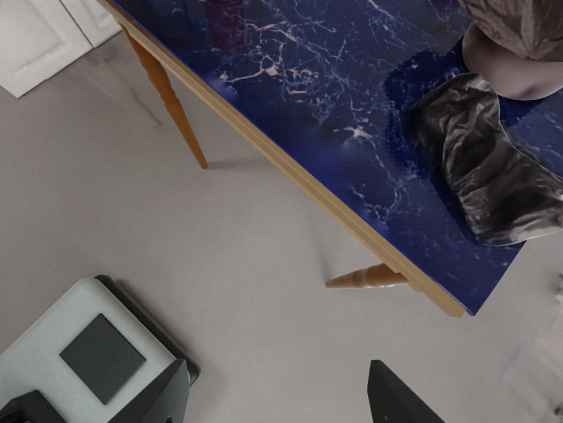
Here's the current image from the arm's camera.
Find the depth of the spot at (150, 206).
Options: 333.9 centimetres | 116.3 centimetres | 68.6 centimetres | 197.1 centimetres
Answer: 116.3 centimetres
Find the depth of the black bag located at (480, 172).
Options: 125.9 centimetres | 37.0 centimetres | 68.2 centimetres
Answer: 37.0 centimetres
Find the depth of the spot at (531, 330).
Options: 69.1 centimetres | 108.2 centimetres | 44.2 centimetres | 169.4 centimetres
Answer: 108.2 centimetres
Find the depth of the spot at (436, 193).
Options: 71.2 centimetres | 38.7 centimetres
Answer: 38.7 centimetres
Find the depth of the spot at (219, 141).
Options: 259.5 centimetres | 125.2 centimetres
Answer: 125.2 centimetres
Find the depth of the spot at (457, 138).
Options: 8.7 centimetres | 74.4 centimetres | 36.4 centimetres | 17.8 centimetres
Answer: 36.4 centimetres
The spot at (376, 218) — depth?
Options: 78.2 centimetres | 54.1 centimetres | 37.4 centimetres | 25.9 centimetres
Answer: 37.4 centimetres
